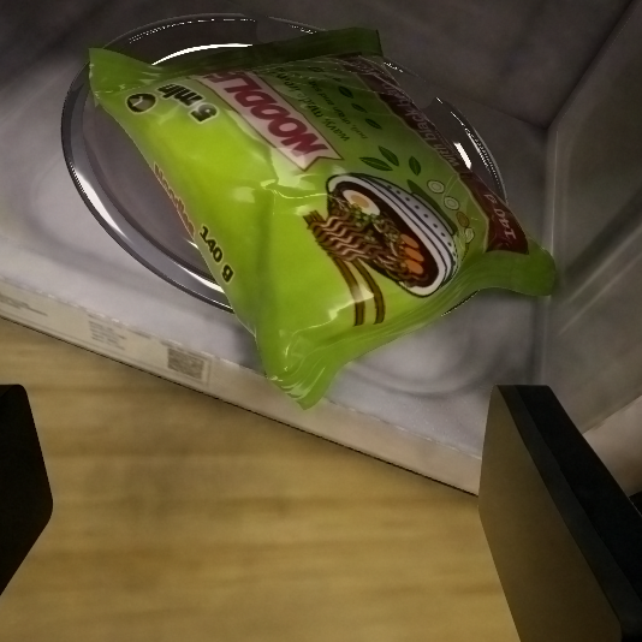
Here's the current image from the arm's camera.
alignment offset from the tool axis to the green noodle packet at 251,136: Left: 1.9 centimeters, up: 3.0 centimeters.
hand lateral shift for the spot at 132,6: Left: 10.3 centimeters.
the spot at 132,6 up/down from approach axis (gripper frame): Up: 9.2 centimeters.
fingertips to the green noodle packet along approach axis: 16.0 centimeters.
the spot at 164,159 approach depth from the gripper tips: 16.3 centimeters.
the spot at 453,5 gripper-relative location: Right: 8.9 centimeters, up: 9.6 centimeters, forward: 33.4 centimeters.
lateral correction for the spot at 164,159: Left.
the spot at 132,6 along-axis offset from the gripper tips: 31.1 centimeters.
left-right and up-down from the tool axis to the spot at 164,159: Left: 5.4 centimeters, up: 2.1 centimeters.
